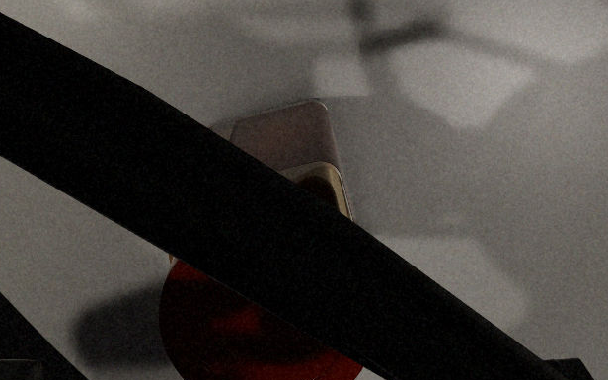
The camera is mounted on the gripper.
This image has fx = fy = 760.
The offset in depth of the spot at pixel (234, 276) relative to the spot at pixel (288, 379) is -12 cm.
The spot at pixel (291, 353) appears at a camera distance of 15 cm.
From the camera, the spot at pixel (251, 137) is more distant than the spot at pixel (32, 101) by 18 cm.
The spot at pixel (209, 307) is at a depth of 15 cm.
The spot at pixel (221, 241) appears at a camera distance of 3 cm.
